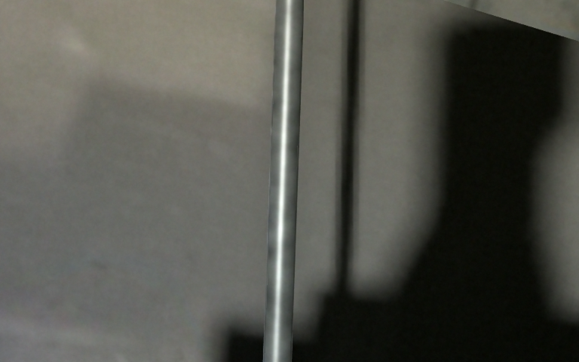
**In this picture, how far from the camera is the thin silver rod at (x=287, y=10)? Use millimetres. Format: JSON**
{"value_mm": 98}

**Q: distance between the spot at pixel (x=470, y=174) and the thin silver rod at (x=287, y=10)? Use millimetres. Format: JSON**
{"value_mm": 75}

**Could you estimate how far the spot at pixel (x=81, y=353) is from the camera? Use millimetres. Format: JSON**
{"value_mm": 175}

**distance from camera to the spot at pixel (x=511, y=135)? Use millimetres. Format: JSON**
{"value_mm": 154}

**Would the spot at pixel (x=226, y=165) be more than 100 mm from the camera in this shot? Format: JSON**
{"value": true}

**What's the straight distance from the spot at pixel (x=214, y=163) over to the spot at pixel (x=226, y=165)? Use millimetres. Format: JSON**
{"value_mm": 3}

